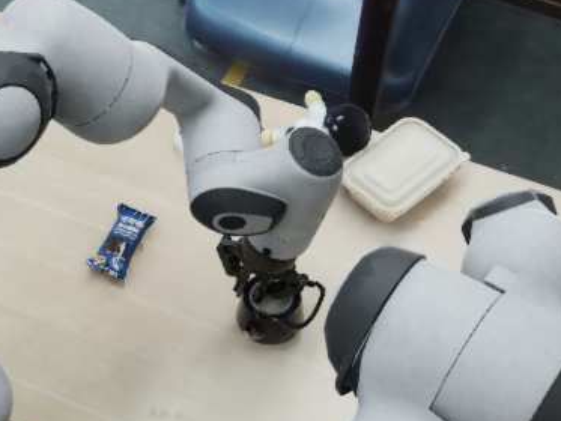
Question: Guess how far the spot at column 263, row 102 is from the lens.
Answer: ~187 cm

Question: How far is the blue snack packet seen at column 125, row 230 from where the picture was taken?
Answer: ~166 cm

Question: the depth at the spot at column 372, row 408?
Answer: ~83 cm

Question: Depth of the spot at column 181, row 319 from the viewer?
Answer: ~161 cm

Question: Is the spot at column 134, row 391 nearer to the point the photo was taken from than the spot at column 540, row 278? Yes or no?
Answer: no

